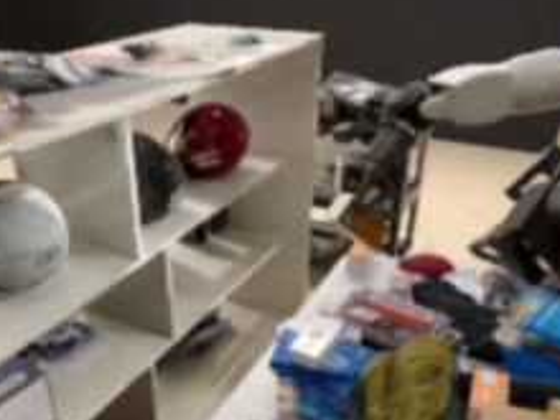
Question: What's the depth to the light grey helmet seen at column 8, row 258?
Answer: 118 centimetres

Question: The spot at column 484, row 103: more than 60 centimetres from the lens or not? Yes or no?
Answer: yes

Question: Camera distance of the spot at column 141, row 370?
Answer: 152 centimetres

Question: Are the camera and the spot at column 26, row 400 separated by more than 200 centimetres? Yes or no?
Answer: no

